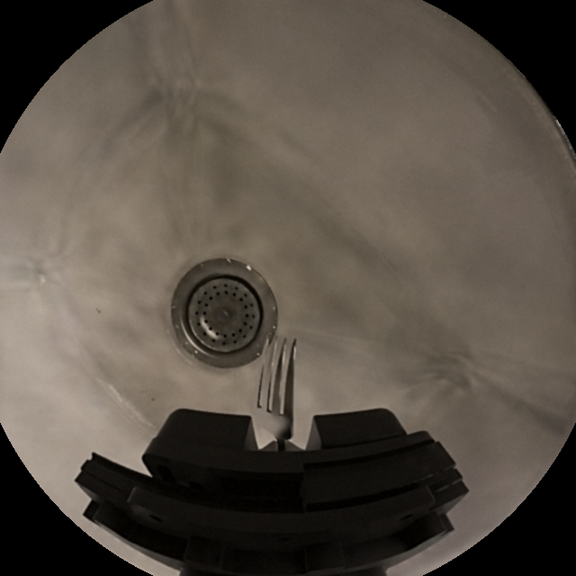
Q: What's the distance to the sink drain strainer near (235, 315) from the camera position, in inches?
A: ~9.6 in
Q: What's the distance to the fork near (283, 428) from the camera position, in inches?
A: ~4.3 in
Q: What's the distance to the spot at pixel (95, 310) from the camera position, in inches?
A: ~7.6 in
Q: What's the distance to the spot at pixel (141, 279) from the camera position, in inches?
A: ~7.9 in
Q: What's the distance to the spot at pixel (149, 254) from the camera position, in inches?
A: ~7.8 in
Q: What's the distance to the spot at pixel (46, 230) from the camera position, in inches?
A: ~5.9 in
